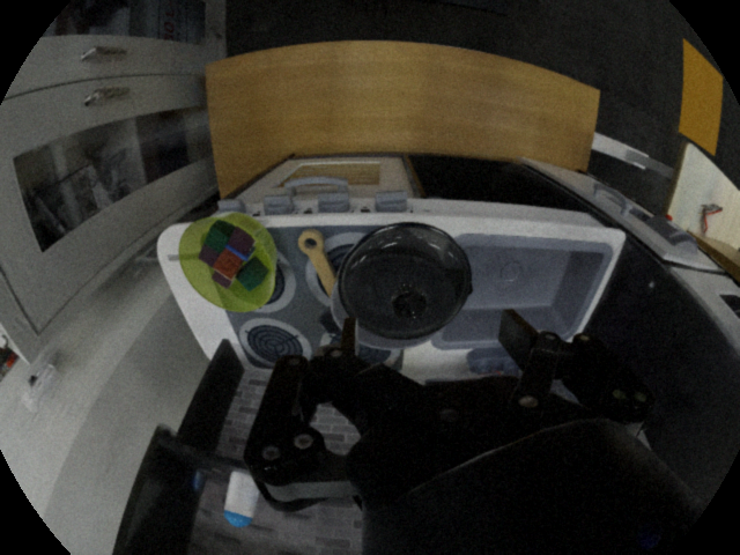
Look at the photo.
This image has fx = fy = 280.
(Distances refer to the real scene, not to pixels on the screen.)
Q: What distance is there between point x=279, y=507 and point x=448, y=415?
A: About 59 millimetres
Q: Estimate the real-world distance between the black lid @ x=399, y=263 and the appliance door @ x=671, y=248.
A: About 400 millimetres
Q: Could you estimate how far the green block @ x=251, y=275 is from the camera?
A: About 294 millimetres
